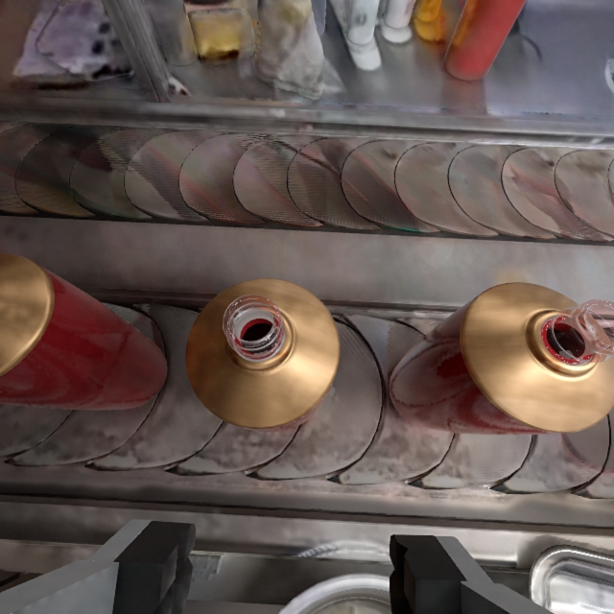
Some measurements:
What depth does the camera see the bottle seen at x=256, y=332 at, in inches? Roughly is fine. Roughly 8in.
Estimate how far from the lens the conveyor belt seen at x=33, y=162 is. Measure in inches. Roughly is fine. Roughly 17in.
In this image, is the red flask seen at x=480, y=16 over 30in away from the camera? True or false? false
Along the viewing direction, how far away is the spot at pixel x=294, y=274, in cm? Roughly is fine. The spot at pixel x=294, y=274 sits about 35cm away.
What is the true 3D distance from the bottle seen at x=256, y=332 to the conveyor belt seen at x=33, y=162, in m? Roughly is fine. Looks like 0.48m.
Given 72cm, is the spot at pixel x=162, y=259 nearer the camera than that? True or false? true
